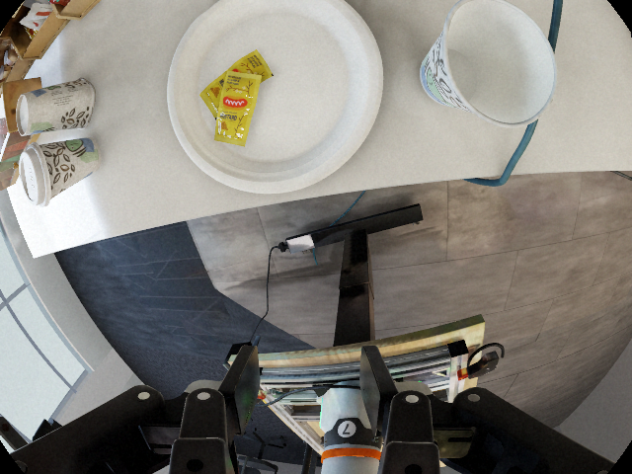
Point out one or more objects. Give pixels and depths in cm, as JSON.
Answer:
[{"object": "white paper plate", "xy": [296, 42], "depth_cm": 20.4}, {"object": "cable", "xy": [505, 176], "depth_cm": 22.0}, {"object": "mustard sachet", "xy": [249, 64], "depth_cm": 21.4}, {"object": "open paper cup", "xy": [517, 81], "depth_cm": 13.1}, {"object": "yellow sachets", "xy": [231, 97], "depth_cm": 22.6}]

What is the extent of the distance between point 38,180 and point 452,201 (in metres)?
1.34

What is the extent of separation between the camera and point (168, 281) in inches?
63.16

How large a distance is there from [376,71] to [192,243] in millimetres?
1466

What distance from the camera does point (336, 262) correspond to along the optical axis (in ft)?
4.35

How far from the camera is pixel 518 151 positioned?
190mm

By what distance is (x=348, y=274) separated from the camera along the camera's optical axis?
0.85 meters

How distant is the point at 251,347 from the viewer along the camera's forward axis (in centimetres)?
10.2

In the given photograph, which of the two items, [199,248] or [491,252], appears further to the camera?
[199,248]

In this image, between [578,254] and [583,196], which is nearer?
[583,196]

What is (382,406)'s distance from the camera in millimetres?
69

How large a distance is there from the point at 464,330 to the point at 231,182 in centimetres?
48.5

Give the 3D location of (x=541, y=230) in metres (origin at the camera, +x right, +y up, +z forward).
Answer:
(1.258, 0.036, 1.058)

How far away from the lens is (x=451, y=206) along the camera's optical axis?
1103mm

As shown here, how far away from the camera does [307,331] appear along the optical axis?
159.4 centimetres

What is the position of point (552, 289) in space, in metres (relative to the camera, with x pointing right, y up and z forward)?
(1.593, -0.356, 1.203)

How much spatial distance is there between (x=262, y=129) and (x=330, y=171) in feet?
0.28

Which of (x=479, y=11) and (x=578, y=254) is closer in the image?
(x=479, y=11)
